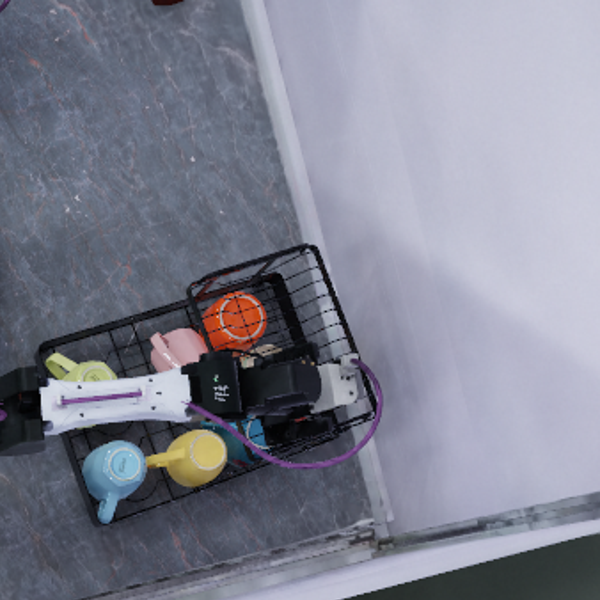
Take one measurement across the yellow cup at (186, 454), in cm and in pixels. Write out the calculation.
True size: about 7.8 cm
Endpoints: (176, 438), (204, 482)
Size in pixels = sqrt((204 - 176)^2 + (482 - 438)^2) = 52 px
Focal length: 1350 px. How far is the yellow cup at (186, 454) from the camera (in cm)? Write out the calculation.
Distance from the camera = focal length * true size / size in pixels = 1350 * 7.8 / 52 = 202.5 cm
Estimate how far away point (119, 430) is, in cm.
205.2
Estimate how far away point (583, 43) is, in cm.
146.9
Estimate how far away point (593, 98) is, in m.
1.47
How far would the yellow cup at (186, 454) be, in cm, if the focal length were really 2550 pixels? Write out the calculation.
Distance from the camera = focal length * true size / size in pixels = 2550 * 7.8 / 52 = 382.5 cm
